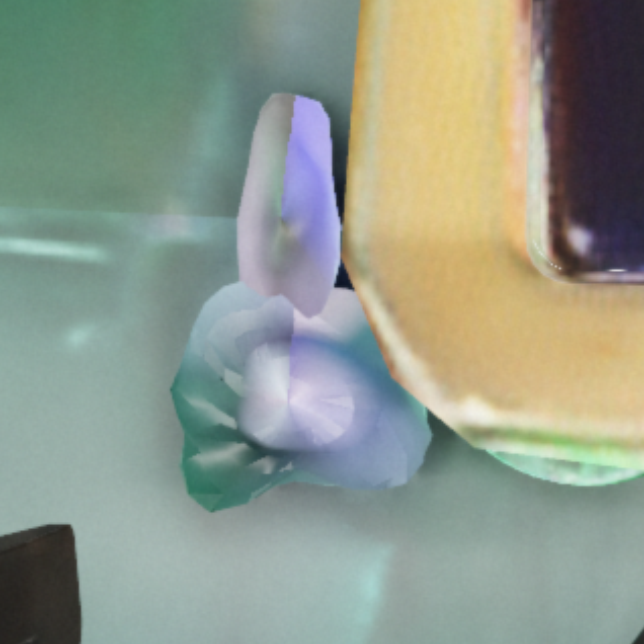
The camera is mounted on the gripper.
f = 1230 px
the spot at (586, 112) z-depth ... 23.2 centimetres.
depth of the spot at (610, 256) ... 23.2 centimetres.
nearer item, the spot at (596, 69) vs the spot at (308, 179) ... The spot at (596, 69).
